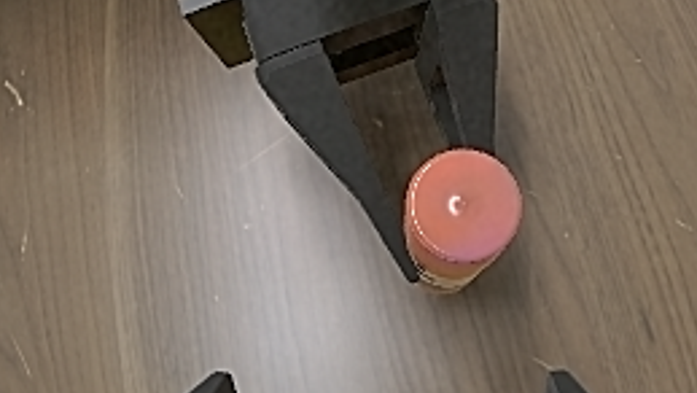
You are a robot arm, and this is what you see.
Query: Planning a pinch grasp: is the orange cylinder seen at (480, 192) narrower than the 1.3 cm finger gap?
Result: no
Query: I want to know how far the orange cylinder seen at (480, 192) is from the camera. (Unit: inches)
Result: 5.8
